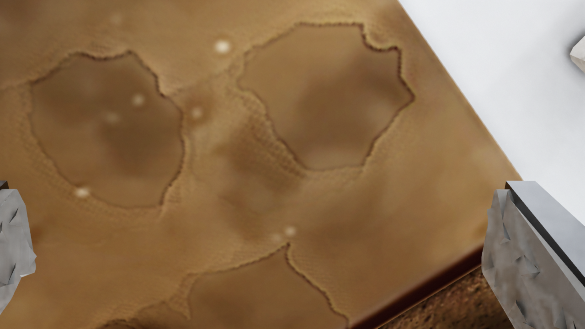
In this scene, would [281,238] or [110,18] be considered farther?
[281,238]

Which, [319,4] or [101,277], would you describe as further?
[101,277]

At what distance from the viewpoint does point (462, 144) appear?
5.90 inches

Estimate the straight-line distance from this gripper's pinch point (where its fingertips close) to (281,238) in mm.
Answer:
78

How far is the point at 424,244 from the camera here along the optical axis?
163mm

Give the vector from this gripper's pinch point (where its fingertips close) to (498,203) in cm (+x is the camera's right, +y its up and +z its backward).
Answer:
(3.6, 0.4, 0.5)

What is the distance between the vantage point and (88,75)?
141mm

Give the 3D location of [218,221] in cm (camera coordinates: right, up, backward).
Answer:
(-2.2, -1.7, -15.8)

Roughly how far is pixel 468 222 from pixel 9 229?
0.12 m

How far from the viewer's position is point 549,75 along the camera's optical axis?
6.96 inches

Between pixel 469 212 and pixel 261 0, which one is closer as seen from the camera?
pixel 261 0

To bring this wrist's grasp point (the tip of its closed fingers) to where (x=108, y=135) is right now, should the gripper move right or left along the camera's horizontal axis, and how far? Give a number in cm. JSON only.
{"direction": "left", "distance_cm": 4.5}

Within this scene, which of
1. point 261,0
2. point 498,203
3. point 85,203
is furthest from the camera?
point 85,203

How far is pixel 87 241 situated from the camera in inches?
6.31

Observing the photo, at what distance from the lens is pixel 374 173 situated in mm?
153

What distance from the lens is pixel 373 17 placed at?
136 millimetres

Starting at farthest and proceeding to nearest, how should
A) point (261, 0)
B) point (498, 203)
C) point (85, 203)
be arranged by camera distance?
point (85, 203) > point (261, 0) > point (498, 203)

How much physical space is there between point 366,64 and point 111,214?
8.4 cm

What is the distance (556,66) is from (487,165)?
1.97 inches

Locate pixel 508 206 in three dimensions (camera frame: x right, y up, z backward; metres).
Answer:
(0.031, -0.006, -0.077)

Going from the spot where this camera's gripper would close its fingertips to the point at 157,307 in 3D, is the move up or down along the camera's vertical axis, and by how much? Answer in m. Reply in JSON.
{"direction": "down", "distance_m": 0.035}

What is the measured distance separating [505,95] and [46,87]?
0.459 ft

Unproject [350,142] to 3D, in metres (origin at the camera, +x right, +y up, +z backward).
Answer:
(0.016, 0.006, -0.149)

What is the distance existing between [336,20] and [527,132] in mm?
88

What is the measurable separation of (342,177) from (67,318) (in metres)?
0.10

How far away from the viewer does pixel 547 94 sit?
0.589 ft

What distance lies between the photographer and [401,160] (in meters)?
0.15
